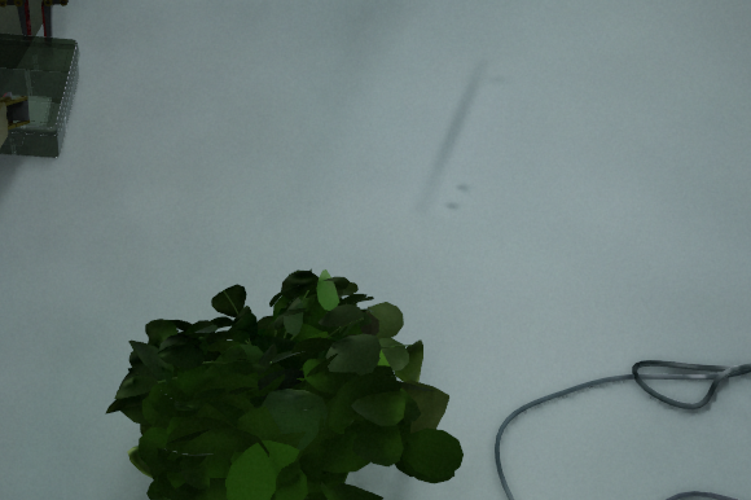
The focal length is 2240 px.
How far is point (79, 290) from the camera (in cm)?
265.9
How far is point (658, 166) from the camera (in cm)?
282.1
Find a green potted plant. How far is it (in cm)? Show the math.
Location: (290, 393)
Edges: (137, 468), (420, 371)
Span in pixels = sqrt((420 - 137)^2 + (468 - 371)^2) = 299 px
Physical span: about 32.5 cm
Depth = focal length * physical span / span in pixels = 2240 * 32.5 / 299 = 243.5 cm
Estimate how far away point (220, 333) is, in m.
2.321
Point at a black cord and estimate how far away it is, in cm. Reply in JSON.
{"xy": [638, 378], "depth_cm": 259.2}
